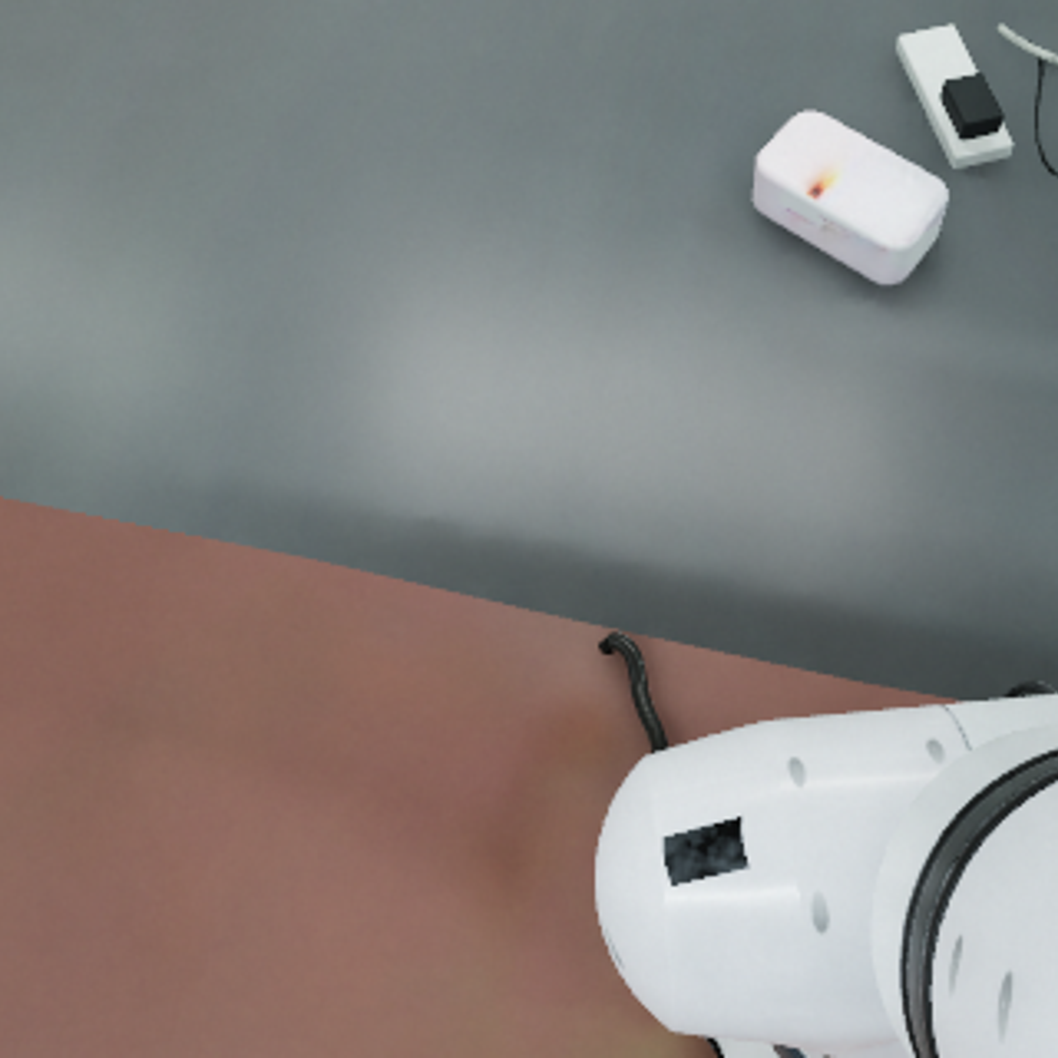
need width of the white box About 15 centimetres
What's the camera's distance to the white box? About 189 centimetres
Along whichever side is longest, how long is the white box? About 24 centimetres
